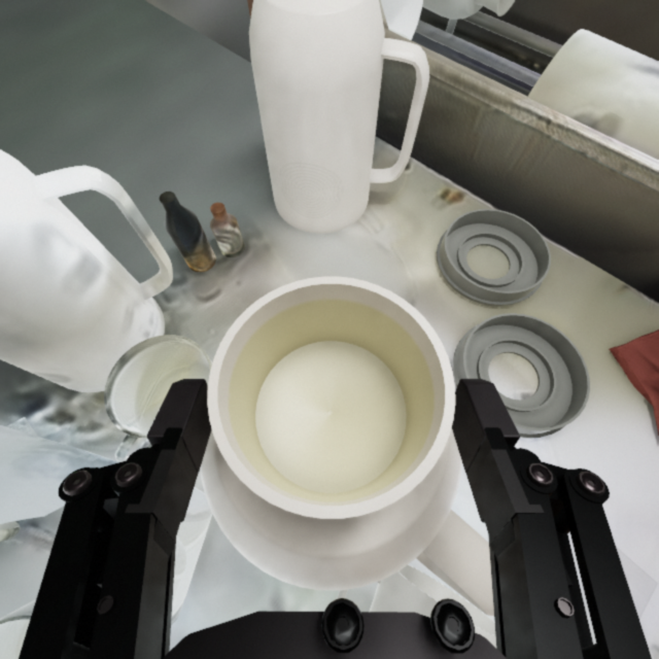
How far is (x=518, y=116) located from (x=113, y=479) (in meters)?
0.515

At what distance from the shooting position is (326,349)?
131mm

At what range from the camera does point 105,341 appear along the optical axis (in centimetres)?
31.6

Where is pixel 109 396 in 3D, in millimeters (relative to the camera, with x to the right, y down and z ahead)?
(-188, 58, 297)

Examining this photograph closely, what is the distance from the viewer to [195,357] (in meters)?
0.353

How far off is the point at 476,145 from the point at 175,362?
47.0 centimetres

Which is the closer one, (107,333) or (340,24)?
(340,24)

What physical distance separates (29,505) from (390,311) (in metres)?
0.284

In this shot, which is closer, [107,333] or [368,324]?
[368,324]

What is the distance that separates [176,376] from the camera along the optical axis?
372 millimetres

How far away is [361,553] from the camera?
0.383 ft

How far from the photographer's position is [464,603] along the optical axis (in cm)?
28.2

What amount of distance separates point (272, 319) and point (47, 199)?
240mm

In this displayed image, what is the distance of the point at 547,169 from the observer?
16.92 inches

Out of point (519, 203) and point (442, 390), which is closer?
point (442, 390)

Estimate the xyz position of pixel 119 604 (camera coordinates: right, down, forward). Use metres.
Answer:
(-0.034, 0.045, 0.057)

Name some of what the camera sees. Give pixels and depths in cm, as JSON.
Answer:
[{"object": "dark bottle", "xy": [200, 246], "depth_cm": 40.1}, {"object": "small bottle", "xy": [230, 227], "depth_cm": 40.5}, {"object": "grey ring", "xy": [552, 414], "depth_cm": 35.7}]

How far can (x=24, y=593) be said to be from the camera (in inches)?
11.16
